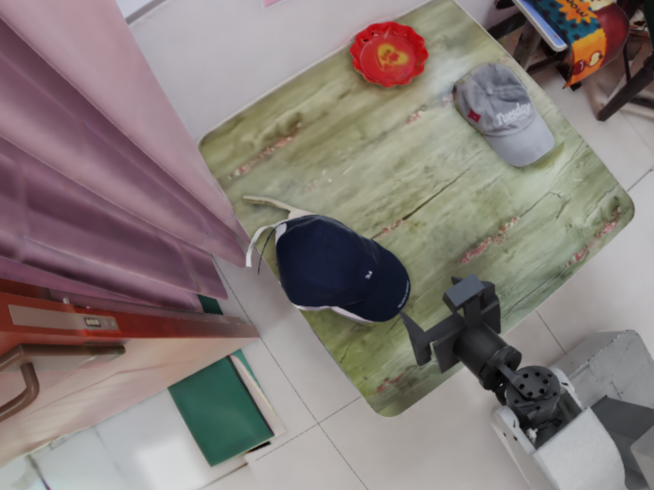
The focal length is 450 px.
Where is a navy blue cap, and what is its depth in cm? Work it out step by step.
Position in the image: (379, 284)
Endpoints: (328, 306), (345, 226)
Apparent size = sqrt((345 - 328)^2 + (306 - 226)^2) = 82 px
Real size ≈ 16.3 cm
Depth = focal length * real size / apparent size = 450 * 16.3 / 82 = 89.5 cm
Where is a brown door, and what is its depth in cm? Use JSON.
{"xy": [25, 373], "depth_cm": 38.2}
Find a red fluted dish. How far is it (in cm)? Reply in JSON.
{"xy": [398, 63], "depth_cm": 108.9}
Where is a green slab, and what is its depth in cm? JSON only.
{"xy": [214, 420], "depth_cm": 131.1}
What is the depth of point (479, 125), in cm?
102.8
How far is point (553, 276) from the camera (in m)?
0.958
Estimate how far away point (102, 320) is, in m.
0.530
